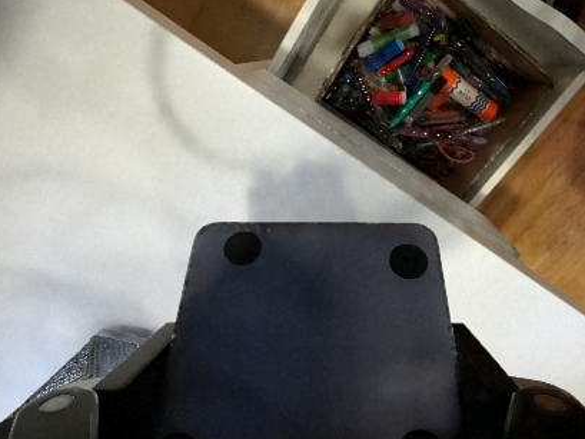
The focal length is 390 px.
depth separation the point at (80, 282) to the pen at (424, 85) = 8.7 inches
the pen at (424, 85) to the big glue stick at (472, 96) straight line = 2.8 inches
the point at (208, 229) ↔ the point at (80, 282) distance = 6.9 inches
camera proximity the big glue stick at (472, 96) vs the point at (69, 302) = The point at (69, 302)
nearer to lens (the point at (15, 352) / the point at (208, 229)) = The point at (208, 229)
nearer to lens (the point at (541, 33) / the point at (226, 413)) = The point at (226, 413)
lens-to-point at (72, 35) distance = 7.6 inches
